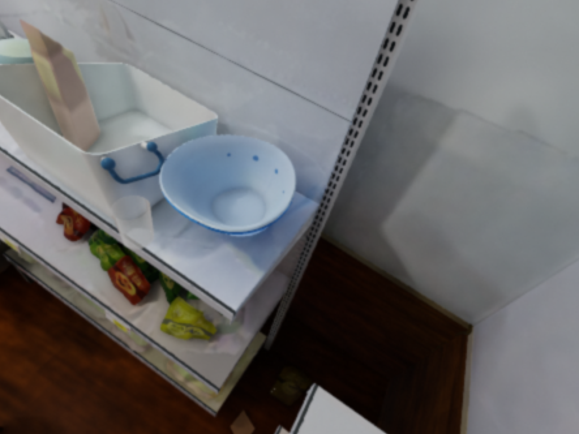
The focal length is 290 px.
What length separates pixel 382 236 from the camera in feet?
3.236

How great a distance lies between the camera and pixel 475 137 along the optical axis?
62.6cm

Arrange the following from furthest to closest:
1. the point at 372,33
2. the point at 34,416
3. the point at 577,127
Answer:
the point at 34,416 > the point at 577,127 > the point at 372,33

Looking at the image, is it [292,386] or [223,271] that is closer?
[223,271]

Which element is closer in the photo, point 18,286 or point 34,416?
point 34,416

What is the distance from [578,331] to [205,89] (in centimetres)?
100.1

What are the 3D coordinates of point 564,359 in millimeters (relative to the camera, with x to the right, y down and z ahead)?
(605, 307, 606)

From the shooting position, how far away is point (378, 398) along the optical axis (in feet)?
5.020

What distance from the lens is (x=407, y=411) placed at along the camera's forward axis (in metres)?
1.220

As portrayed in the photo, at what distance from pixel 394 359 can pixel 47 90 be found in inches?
62.00

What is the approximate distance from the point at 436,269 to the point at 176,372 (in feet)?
3.503

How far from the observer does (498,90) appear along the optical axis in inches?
21.32

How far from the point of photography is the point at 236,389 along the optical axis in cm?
147.8

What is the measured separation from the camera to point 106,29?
725 millimetres

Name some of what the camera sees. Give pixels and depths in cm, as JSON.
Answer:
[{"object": "light blue container", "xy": [236, 167], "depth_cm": 65.2}, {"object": "clear container", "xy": [128, 209], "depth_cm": 55.1}]

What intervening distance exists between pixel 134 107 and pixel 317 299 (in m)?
1.097

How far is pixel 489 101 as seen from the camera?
0.563 meters

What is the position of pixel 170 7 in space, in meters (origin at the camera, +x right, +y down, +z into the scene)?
(-0.241, -0.438, 0.586)
